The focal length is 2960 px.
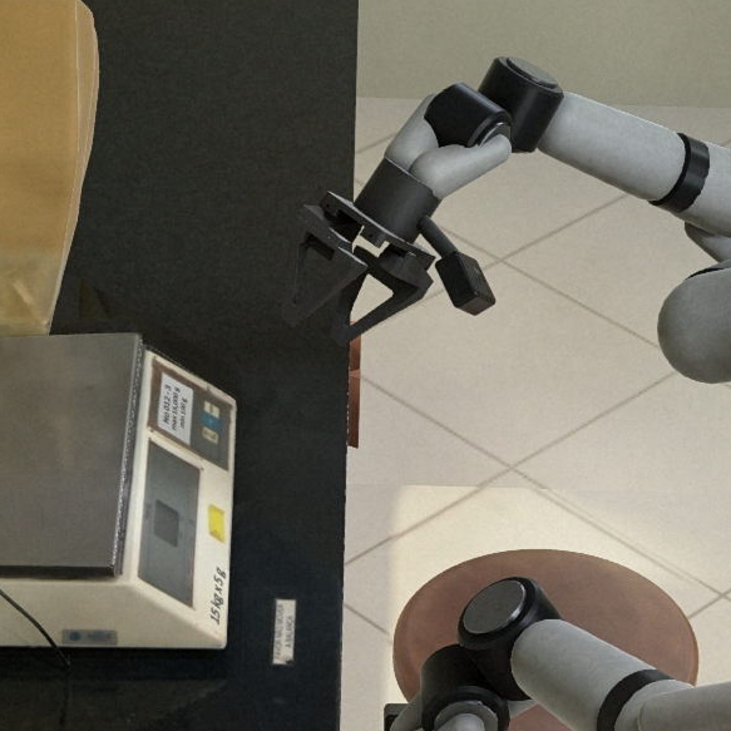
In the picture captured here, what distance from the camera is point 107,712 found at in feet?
7.919

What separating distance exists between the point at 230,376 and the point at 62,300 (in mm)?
212

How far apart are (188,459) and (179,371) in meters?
0.123

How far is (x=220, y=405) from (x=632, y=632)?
45.9 centimetres

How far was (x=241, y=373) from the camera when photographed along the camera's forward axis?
2.822 metres

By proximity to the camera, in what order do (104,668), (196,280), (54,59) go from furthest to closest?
(196,280)
(54,59)
(104,668)

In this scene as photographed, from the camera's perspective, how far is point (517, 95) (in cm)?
233.3

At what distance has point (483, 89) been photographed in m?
2.351

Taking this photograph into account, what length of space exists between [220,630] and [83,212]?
72.4 cm

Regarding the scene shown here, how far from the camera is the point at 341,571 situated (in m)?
2.575

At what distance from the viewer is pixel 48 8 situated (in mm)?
2730

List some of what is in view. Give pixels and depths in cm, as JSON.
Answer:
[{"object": "large scale", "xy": [158, 556], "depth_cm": 248.0}]

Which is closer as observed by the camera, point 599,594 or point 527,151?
point 527,151

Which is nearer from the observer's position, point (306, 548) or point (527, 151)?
point (527, 151)

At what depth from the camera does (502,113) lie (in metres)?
2.306

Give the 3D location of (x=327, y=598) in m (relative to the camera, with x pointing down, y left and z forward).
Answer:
(0.200, 0.032, 2.543)

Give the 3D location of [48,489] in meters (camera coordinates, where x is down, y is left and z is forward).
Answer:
(0.105, 0.267, 2.499)

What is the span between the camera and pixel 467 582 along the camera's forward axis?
288.1 centimetres
